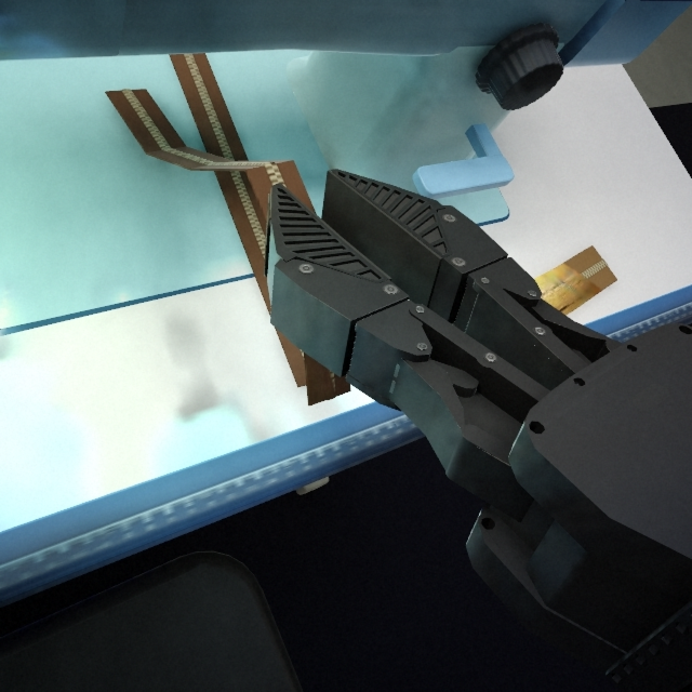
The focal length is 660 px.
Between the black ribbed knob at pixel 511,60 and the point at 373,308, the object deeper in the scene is the black ribbed knob at pixel 511,60.
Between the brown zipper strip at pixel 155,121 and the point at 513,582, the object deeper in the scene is the brown zipper strip at pixel 155,121.
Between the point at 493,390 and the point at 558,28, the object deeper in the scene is the point at 558,28.
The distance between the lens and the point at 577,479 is 14.4 cm.
